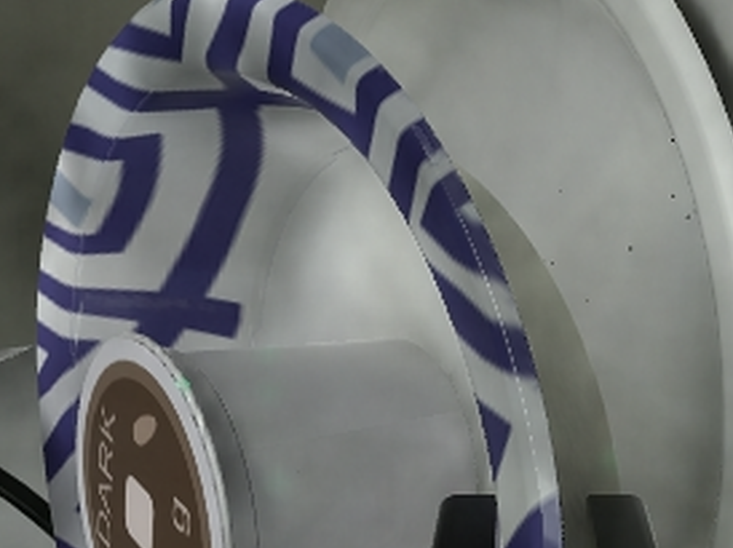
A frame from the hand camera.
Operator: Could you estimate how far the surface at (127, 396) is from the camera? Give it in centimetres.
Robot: 21 centimetres, roughly.
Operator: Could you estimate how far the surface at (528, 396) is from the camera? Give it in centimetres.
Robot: 16 centimetres, roughly.
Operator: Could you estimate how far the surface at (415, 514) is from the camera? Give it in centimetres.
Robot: 21 centimetres, roughly.
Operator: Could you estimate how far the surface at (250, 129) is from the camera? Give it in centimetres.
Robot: 24 centimetres, roughly.
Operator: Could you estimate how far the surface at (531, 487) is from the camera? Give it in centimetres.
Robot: 16 centimetres, roughly.
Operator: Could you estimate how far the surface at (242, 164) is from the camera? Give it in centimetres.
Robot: 25 centimetres, roughly.
